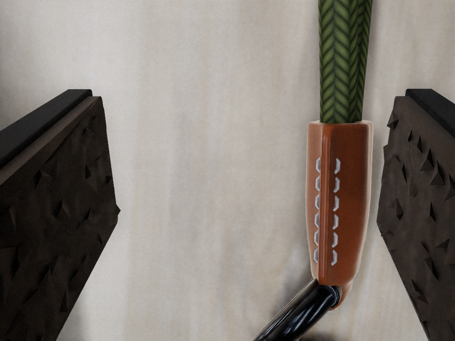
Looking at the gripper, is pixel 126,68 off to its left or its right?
Left, that's it.
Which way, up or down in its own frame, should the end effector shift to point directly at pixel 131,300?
In the tool frame, pointing straight at pixel 131,300 requires the gripper to move down.
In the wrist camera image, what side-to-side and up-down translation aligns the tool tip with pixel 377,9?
Approximately 3.0 cm to the right and 2.2 cm up.
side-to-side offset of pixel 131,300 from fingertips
3.0 cm to the left or so.
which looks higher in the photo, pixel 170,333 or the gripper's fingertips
In the photo, the gripper's fingertips appear higher than pixel 170,333.
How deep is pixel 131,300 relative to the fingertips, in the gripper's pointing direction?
It's 1.9 cm.
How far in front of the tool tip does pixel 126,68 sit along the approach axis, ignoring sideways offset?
Still 3.7 cm.
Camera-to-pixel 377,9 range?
Roughly 10.9 cm from the viewpoint.
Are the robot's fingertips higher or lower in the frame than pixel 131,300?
In the frame, the robot's fingertips appear higher than pixel 131,300.
